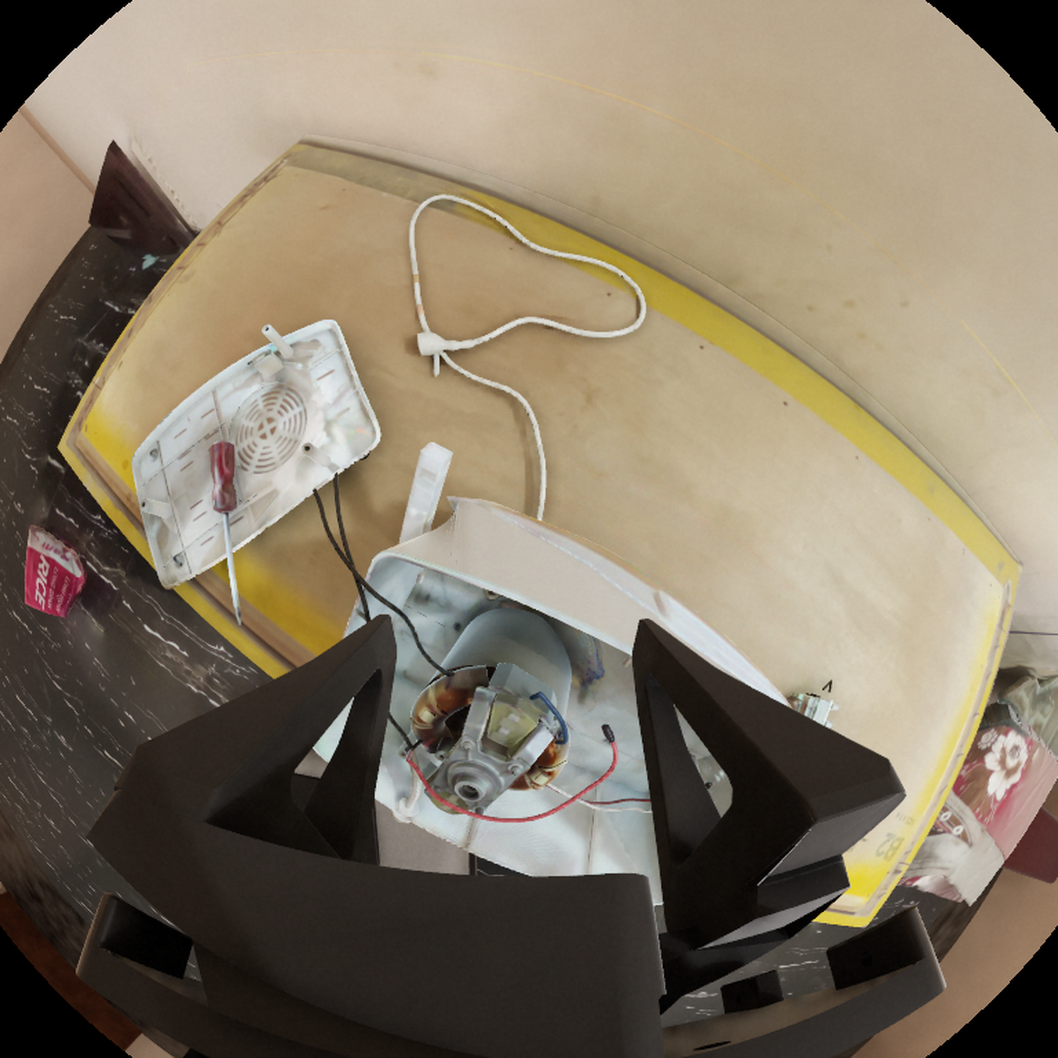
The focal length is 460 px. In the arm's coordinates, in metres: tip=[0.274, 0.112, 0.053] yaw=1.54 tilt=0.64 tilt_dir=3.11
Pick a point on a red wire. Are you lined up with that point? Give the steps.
Red wire: pixel (608, 773)
Going straight down, the gripper lands at: (515, 611)
Gap right in the picture ≈ 0.039 m
Gap up in the picture ≈ -0.065 m
Picture right, in the arm's axes = (cos(yaw), sin(yaw)) = (cos(1.54), sin(1.54)) = (0.031, 1.000)
Picture up, in the arm's axes = (-sin(yaw), cos(yaw)) = (-1.000, 0.031)
Move = gap right × picture right + gap up × picture up = 0.039 × (0.031, 1.000) + (-0.065) × (-1.000, 0.031) = (0.066, 0.037) m
Target = tip + move = (0.274, 0.112) + (0.066, 0.037) = (0.340, 0.149) m
Length of the move = √(0.066² + 0.037²) = 0.076 m
Lined up (within 0.02 m)? 0.076 ≥ 0.02, so no
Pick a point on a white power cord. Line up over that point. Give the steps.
White power cord: pixel (427, 342)
Going straight down, the gripper lands at: (515, 611)
Gap right in the picture ≈ -0.072 m
Gap up in the picture ≈ 0.195 m
Picture right, in the arm's axes = (cos(yaw), sin(yaw)) = (cos(1.54), sin(1.54)) = (0.031, 1.000)
Picture up, in the arm's axes = (-sin(yaw), cos(yaw)) = (-1.000, 0.031)
Move = gap right × picture right + gap up × picture up = -0.072 × (0.031, 1.000) + 0.195 × (-1.000, 0.031) = (-0.197, -0.066) m
Target = tip + move = (0.274, 0.112) + (-0.197, -0.066) = (0.077, 0.046) m
Length of the move = √((-0.197)² + (-0.066)²) = 0.208 m
Lined up already (within 0.02 m)? 0.208 ≥ 0.02, so no
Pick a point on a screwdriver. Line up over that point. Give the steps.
Screwdriver: pixel (223, 492)
Going straight down, the gripper lands at: (515, 611)
Gap right in the picture ≈ -0.215 m
Gap up in the picture ≈ 0.072 m
Picture right, in the arm's axes = (cos(yaw), sin(yaw)) = (cos(1.54), sin(1.54)) = (0.031, 1.000)
Picture up, in the arm's axes = (-sin(yaw), cos(yaw)) = (-1.000, 0.031)
Move = gap right × picture right + gap up × picture up = -0.215 × (0.031, 1.000) + 0.072 × (-1.000, 0.031) = (-0.079, -0.213) m
Target = tip + move = (0.274, 0.112) + (-0.079, -0.213) = (0.195, -0.101) m
Length of the move = √((-0.079)² + (-0.213)²) = 0.227 m
Lined up already (within 0.02 m)? 0.227 ≥ 0.02, so no
